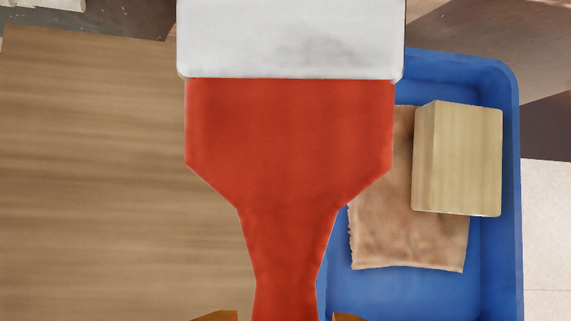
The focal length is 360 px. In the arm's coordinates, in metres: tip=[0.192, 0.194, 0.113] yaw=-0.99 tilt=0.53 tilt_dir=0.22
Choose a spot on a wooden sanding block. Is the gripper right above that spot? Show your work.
Wooden sanding block: pixel (468, 154)
Going straight down, the gripper lands at: (242, 239)
Offset right in the picture ≈ 0.173 m
Offset up in the picture ≈ 0.070 m
Picture right, in the arm's axes = (cos(yaw), sin(yaw)) = (cos(-0.99), sin(-0.99)) = (0.549, -0.836)
Picture up, in the arm's axes = (-sin(yaw), cos(yaw)) = (0.836, 0.549)
Move = offset right × picture right + offset up × picture up = 0.173 × (0.549, -0.836) + 0.070 × (0.836, 0.549) = (0.153, -0.106) m
New position = tip + move = (0.192, 0.194) + (0.153, -0.106) = (0.345, 0.088) m
Length of the move = √(0.153² + (-0.106)²) = 0.186 m
Lined up (within 0.02 m)? 0.186 ≥ 0.02, so no
